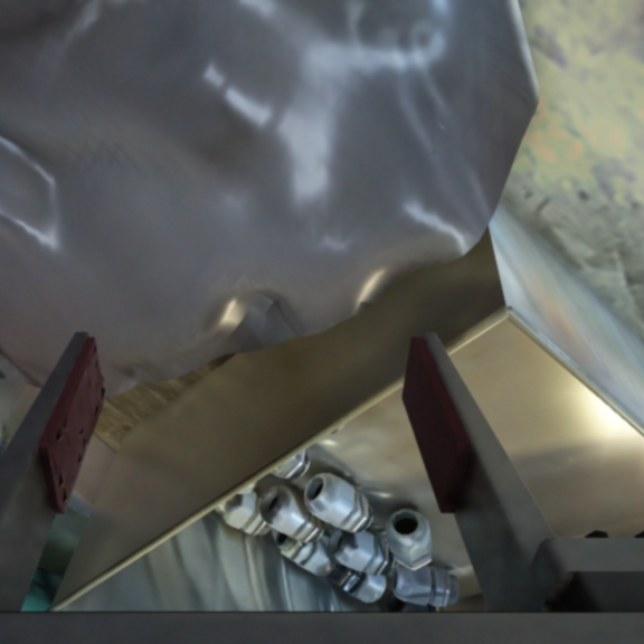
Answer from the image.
What's the minimum gripper opening that fits around the grey fitting @ column 416, row 531? Roughly is fine. Say it as you would aloud.
Answer:
three centimetres
